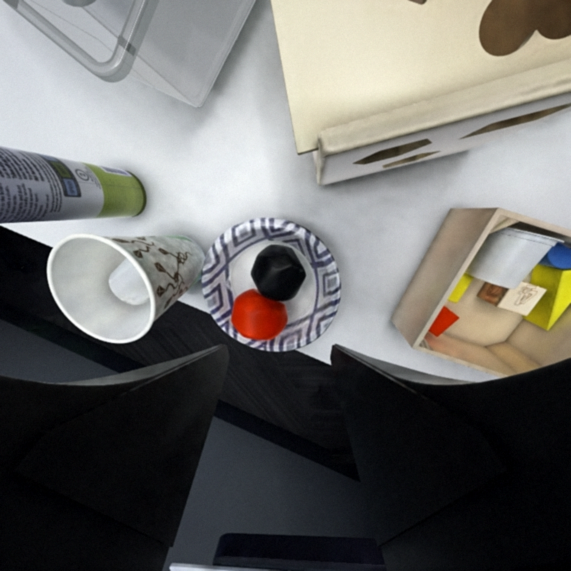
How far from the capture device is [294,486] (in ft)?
3.54

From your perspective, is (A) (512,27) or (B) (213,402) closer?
(B) (213,402)

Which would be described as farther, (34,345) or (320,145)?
(34,345)

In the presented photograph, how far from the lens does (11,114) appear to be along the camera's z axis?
0.806 feet

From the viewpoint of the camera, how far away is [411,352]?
280mm

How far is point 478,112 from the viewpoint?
86mm

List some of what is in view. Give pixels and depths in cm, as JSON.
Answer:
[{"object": "red block", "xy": [256, 326], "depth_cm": 21.9}, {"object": "paper cup", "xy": [83, 254], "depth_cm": 18.7}, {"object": "black faceted block", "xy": [281, 277], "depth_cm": 21.1}]

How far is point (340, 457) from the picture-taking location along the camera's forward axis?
4.091 feet

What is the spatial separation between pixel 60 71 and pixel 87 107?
37mm

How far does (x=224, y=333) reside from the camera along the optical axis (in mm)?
1143

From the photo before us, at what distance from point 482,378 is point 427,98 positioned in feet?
1.07

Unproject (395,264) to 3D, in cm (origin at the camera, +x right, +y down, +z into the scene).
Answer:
(12.1, -2.3, 24.7)

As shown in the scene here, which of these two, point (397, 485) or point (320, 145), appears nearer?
point (397, 485)

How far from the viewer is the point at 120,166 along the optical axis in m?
0.25

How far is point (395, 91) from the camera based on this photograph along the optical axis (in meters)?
0.10

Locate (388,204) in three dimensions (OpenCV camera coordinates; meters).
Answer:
(0.105, -0.083, 0.228)

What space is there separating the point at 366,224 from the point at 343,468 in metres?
1.52

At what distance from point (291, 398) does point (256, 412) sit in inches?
9.28
